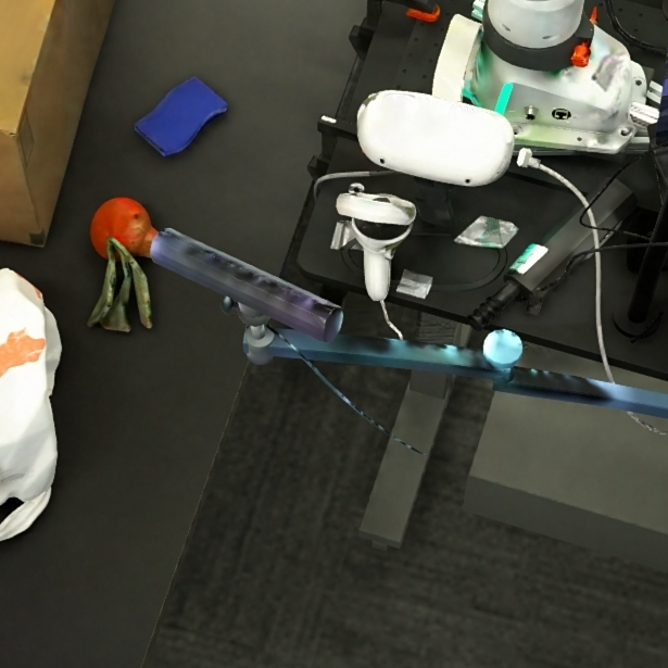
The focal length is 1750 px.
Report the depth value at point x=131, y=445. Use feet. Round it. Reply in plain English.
Around 7 feet.
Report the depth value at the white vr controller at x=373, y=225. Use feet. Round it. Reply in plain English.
Around 7 feet.
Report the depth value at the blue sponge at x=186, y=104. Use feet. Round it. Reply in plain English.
Around 8 feet.
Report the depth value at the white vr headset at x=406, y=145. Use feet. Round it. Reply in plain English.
Around 6 feet.
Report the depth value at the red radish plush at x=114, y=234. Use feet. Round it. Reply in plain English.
Around 7 feet.
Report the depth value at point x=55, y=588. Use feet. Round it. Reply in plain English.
Around 7 feet.
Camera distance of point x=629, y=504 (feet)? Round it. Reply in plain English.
Around 9 feet.
